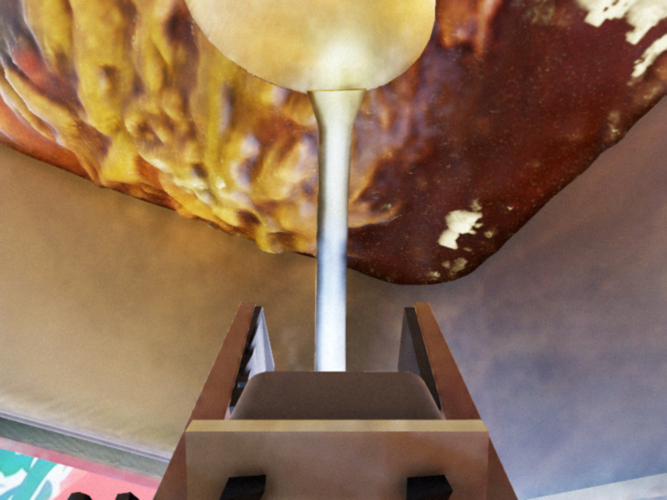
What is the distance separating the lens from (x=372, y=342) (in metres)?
0.222

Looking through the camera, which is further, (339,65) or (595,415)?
(595,415)

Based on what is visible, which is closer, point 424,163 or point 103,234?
point 424,163

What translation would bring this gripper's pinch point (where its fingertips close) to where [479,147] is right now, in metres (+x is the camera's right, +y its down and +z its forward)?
(0.058, -0.068, 0.037)

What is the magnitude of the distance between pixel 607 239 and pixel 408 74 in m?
0.089

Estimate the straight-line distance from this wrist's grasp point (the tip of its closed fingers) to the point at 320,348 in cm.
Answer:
0.8

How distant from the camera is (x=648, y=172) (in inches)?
5.32

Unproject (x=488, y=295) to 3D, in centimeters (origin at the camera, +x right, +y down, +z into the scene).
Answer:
(7.6, 2.2, 20.4)

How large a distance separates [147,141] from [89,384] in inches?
4.11

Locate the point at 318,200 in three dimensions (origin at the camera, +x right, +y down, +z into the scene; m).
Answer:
(-0.004, -0.013, 0.107)

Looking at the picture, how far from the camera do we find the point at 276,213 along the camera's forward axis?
7.33 inches

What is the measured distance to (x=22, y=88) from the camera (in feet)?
0.544

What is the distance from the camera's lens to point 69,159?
0.685 ft

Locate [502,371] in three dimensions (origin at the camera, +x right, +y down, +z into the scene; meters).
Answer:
(0.072, 0.052, 0.178)

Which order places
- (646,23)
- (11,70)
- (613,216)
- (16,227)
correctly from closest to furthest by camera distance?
(646,23) < (613,216) < (11,70) < (16,227)

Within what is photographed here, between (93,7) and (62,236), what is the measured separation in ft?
0.365

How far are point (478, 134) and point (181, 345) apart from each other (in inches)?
6.22

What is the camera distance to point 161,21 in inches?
5.46

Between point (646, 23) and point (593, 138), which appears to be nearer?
point (646, 23)

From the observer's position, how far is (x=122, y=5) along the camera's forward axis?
140 mm

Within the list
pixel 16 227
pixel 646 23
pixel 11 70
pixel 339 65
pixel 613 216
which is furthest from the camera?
pixel 16 227

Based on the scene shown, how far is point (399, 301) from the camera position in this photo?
0.780 feet

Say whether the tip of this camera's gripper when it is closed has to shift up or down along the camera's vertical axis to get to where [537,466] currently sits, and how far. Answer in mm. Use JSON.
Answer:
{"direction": "down", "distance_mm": 49}

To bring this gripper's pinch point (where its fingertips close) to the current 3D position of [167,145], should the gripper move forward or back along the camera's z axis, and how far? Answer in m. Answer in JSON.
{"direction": "forward", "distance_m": 0.033}

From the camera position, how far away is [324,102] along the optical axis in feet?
0.303

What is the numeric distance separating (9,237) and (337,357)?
0.170 meters

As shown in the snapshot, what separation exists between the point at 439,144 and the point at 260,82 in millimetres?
73
